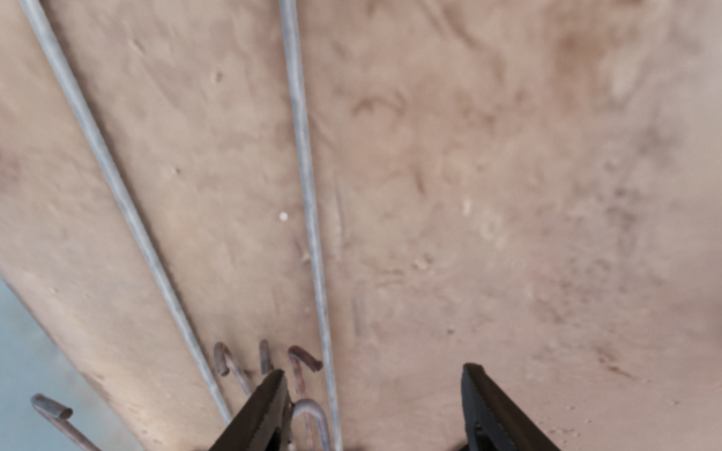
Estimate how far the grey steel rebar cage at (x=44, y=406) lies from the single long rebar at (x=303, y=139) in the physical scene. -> 26.9 centimetres
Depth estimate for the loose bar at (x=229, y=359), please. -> 28.8 centimetres
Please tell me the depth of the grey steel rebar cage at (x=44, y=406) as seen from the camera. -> 21.8 centimetres
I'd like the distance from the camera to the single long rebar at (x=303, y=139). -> 18.7 centimetres
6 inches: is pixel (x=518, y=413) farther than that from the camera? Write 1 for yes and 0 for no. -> 0
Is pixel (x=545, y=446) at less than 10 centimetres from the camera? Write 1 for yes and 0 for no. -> 1
